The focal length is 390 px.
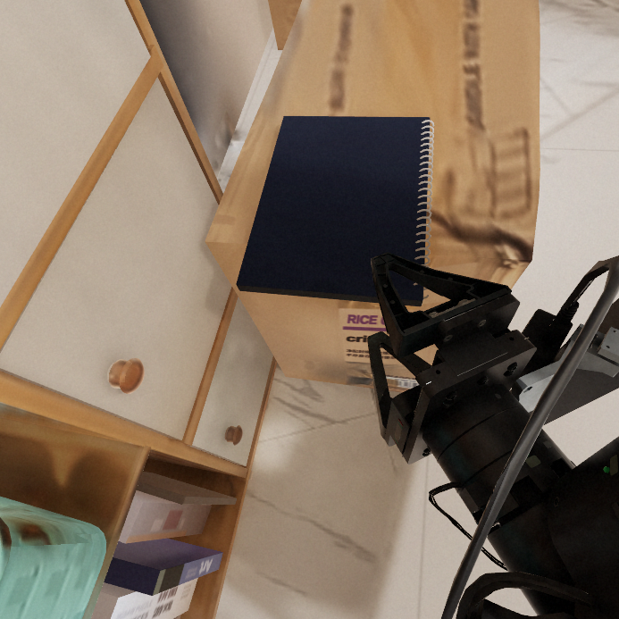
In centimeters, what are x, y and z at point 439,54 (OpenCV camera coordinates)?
(15.6, -30.5, 46.9)

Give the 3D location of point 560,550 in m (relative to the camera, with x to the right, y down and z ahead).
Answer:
(0.095, 0.091, 0.145)

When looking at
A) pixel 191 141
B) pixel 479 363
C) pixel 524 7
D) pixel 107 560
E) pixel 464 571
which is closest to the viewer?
pixel 464 571

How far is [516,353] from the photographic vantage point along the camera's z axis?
0.638 ft

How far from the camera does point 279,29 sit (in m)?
1.186

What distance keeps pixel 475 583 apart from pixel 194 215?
34.4 centimetres

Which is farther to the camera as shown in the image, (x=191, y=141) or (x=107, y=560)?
(x=191, y=141)

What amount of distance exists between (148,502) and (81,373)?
239 mm

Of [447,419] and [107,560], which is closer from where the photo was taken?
[447,419]

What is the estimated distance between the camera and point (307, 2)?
1.862 feet

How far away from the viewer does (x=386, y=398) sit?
0.287 m

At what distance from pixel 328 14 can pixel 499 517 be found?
62.3 centimetres

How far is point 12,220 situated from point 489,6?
0.594 meters

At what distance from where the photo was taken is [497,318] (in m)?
0.203

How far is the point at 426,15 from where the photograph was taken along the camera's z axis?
50.9cm

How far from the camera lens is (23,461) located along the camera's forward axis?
13.27 inches

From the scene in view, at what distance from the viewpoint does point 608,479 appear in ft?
0.404
